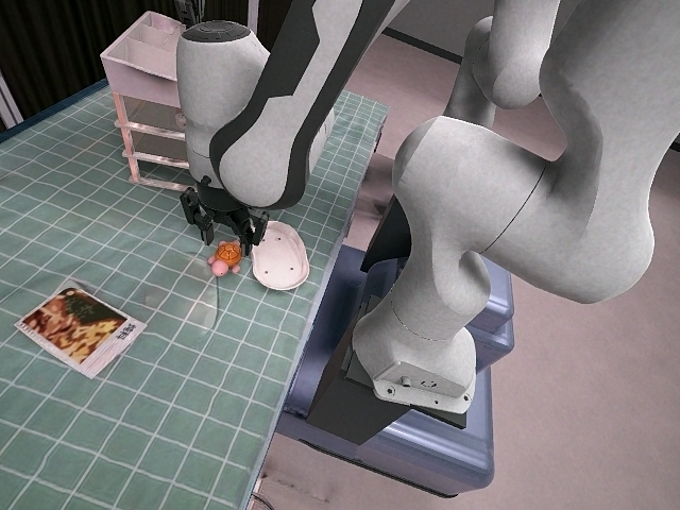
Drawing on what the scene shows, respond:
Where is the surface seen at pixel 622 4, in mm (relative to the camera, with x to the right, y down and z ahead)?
(173, -154, 212)

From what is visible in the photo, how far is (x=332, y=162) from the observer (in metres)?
0.909

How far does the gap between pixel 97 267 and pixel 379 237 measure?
689 mm

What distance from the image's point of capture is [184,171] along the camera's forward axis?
748mm

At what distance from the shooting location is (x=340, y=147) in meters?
0.963

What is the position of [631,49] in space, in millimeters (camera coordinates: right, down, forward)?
(181, -127, 214)

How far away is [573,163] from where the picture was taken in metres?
0.273

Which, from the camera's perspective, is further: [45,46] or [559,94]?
[45,46]

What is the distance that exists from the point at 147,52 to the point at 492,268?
2.564 ft

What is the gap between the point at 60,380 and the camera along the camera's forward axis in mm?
451

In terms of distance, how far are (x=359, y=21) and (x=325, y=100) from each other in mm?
59

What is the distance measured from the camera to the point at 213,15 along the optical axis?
4.407ft

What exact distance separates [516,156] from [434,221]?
0.302 ft

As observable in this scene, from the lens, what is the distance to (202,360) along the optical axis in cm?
51.3

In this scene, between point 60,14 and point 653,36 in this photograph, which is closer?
point 653,36

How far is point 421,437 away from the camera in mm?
855

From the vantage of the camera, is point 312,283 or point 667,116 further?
point 312,283
